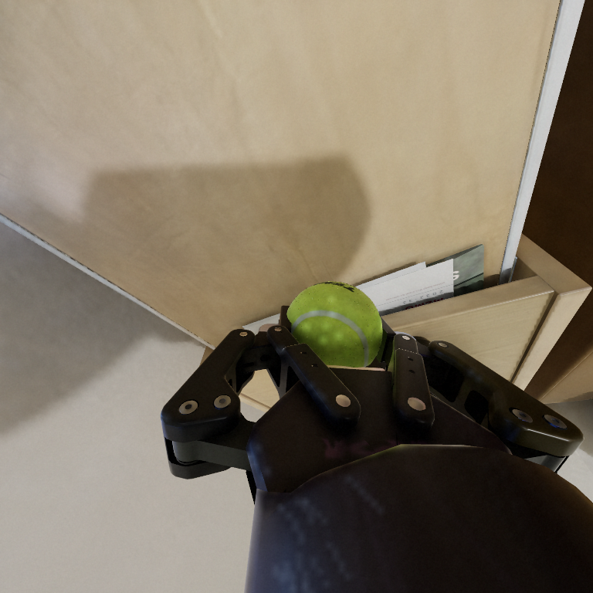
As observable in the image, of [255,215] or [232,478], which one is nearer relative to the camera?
[255,215]

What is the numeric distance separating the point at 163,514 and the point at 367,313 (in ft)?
1.292

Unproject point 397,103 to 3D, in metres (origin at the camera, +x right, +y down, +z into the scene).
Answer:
(0.052, -0.100, 0.110)

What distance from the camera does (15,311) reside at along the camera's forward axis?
0.731 ft

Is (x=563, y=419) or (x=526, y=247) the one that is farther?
(x=526, y=247)

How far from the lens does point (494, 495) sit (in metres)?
0.030

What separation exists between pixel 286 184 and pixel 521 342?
10.56 inches

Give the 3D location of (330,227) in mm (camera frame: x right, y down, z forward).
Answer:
(26, -53, 162)

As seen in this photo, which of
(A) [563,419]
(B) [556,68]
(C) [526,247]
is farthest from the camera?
(C) [526,247]

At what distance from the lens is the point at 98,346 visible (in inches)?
10.90

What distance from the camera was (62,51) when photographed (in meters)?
0.098

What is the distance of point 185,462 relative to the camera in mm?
69

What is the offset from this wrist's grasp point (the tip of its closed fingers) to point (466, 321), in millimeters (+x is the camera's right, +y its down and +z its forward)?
(126, 6, 16)

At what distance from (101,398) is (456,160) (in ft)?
1.380

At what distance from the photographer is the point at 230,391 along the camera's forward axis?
75 millimetres

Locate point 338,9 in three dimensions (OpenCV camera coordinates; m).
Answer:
(0.018, -0.119, 0.089)

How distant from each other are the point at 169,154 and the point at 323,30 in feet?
0.327

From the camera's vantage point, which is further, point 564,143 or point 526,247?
point 564,143

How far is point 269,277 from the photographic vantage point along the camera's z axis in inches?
7.92

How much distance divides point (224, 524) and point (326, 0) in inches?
23.16

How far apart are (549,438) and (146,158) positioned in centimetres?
22.6

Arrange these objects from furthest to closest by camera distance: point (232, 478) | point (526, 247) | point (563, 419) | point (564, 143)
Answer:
point (232, 478)
point (564, 143)
point (526, 247)
point (563, 419)

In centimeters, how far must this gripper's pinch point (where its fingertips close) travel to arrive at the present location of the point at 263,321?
9.3

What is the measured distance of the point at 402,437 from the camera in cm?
6.6

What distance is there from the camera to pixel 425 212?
6.00 inches

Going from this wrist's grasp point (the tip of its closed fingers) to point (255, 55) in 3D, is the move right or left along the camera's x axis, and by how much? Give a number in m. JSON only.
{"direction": "left", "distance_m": 0.043}

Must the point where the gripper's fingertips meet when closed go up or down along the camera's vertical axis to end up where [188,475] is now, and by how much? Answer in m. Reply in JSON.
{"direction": "down", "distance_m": 0.043}
